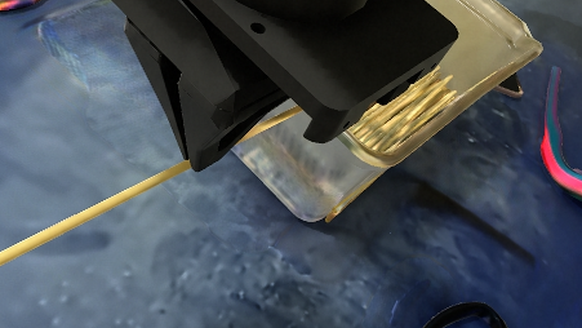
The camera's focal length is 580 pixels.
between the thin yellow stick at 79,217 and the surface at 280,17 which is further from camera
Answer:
thin yellow stick at 79,217
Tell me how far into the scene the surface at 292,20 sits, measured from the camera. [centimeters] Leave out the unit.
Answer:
14.8
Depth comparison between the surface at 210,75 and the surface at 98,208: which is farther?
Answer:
surface at 98,208
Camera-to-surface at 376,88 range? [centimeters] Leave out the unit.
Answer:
14.4
